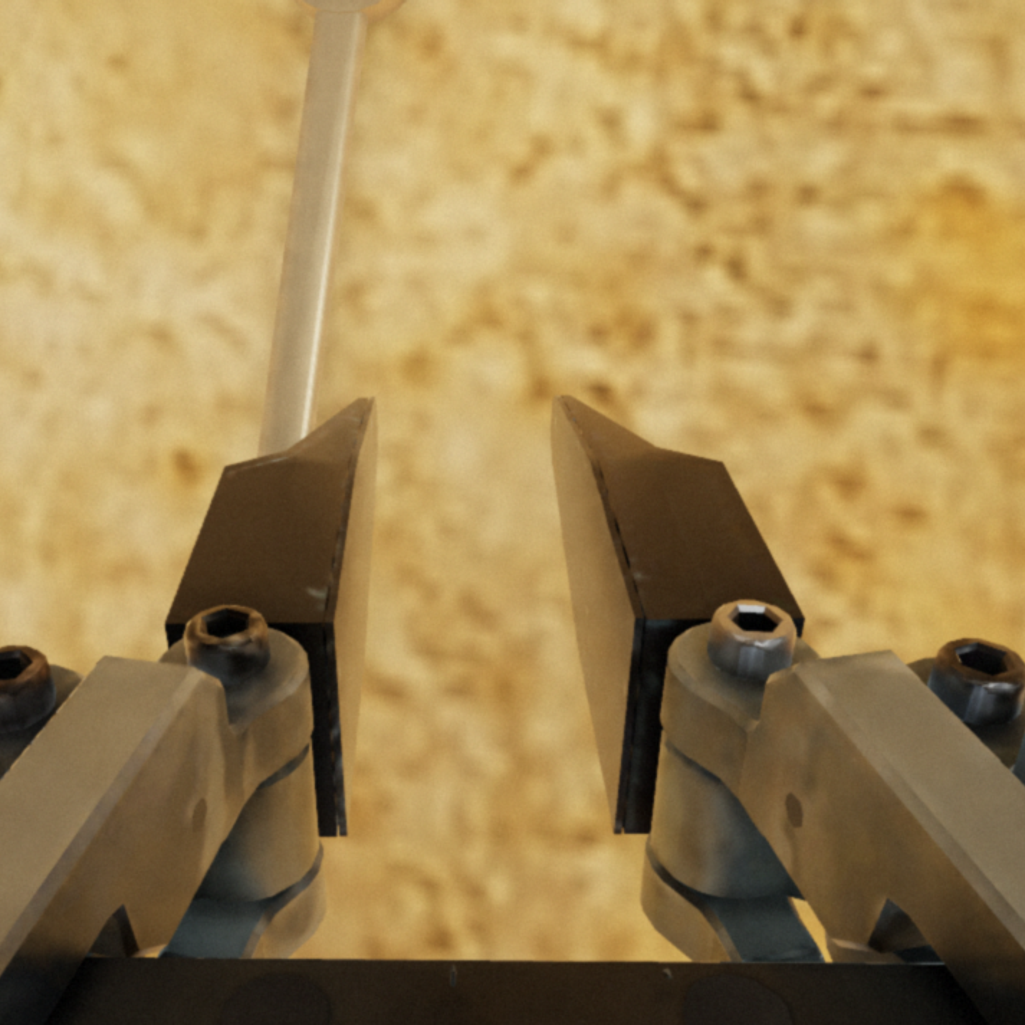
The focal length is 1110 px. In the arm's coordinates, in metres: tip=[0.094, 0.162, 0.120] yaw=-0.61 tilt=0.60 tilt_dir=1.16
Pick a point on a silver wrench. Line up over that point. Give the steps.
Silver wrench: at (334, 153)
Where the gripper would land: (486, 454)
Gap right in the image ≈ -0.022 m
Gap up in the image ≈ 0.046 m
Image right, in the arm's axes = (cos(yaw), sin(yaw)) = (cos(-0.61), sin(-0.61)) = (0.820, -0.573)
Image up, in the arm's axes = (-sin(yaw), cos(yaw)) = (0.573, 0.820)
Move = gap right × image right + gap up × image up = -0.022 × (0.820, -0.573) + 0.046 × (0.573, 0.820) = (0.008, 0.050) m
Target = tip + move = (0.094, 0.162) + (0.008, 0.050) = (0.102, 0.212) m
Length of the move = √(0.008² + 0.050²) = 0.051 m
Lined up before the move (within 0.02 m)? 0.051 ≥ 0.02, so no
